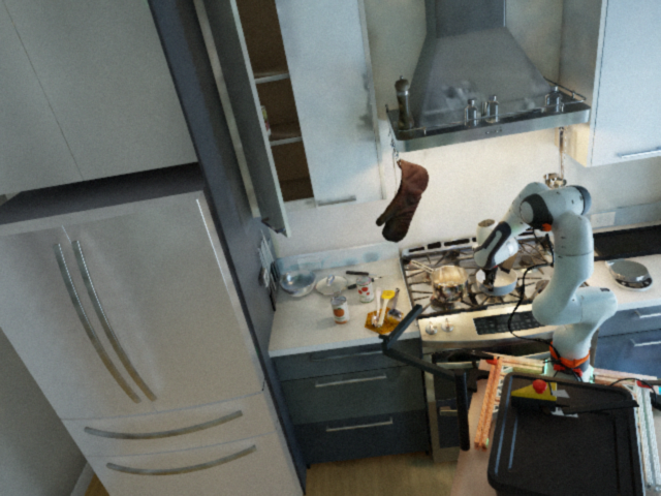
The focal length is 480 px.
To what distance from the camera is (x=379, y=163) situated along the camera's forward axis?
6.766 ft

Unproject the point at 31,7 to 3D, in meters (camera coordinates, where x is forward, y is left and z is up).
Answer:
(1.497, 0.938, 0.753)

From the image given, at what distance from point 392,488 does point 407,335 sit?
0.908 metres

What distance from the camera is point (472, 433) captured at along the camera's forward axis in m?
1.626

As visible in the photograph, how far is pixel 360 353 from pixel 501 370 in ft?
2.010

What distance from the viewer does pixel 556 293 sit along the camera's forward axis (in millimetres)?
1482

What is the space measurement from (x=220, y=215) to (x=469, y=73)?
1.124m

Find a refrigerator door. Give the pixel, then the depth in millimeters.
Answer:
(169, 300), 1745 millimeters

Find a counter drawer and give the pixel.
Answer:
[371,397]

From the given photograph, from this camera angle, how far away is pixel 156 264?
1.670 metres

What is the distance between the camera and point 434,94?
6.260 feet

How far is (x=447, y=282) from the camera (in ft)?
7.462

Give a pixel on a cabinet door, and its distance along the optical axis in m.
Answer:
(249,123), 1.835 m

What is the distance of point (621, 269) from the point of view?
217.0 cm

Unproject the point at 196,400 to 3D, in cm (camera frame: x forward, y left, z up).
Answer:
(198.7, 55.7, -63.4)

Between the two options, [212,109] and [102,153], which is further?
[212,109]

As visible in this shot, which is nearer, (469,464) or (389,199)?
(469,464)

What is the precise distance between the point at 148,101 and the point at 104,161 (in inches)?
11.47

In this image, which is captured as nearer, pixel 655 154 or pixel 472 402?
pixel 472 402

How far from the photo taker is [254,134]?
1836 millimetres
